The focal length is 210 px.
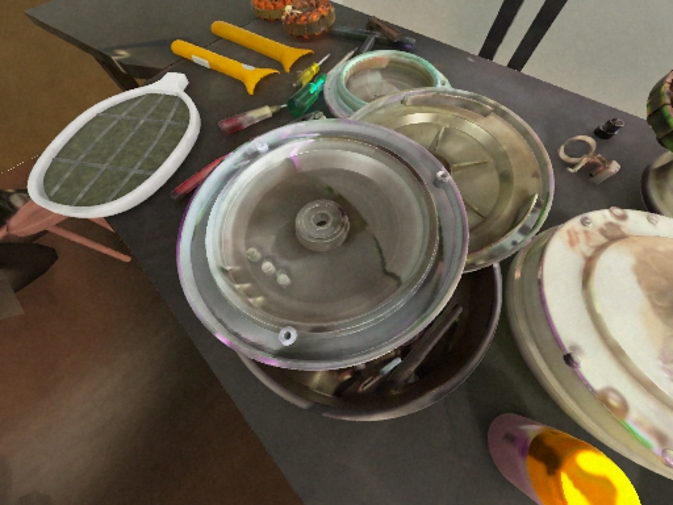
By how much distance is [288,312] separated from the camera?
0.134 meters

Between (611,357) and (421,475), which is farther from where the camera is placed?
(421,475)

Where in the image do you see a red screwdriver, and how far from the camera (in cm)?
(233, 126), 32.6 cm

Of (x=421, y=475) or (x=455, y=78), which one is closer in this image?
(x=421, y=475)

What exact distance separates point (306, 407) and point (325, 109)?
15.82 inches

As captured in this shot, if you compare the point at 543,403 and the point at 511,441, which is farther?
the point at 543,403

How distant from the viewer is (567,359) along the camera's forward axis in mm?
144

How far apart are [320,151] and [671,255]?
29.1 cm

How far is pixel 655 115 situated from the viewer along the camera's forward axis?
0.214 meters

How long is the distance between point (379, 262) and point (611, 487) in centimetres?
18.0

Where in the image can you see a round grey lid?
(379, 222)

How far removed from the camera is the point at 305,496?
16.6 centimetres

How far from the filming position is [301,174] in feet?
0.629

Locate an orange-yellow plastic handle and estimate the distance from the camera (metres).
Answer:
[249, 80], 0.375 metres

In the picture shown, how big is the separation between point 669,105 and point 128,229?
596 millimetres

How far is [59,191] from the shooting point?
0.280 meters

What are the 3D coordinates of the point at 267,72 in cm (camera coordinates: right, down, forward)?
(-12.5, -32.4, 38.4)

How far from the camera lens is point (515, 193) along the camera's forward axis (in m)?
0.183

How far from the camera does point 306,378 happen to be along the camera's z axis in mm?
169

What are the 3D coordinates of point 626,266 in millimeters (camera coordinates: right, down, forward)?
(221, 11, 162)

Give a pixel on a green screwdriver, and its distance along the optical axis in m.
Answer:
(295, 107), 0.332 m
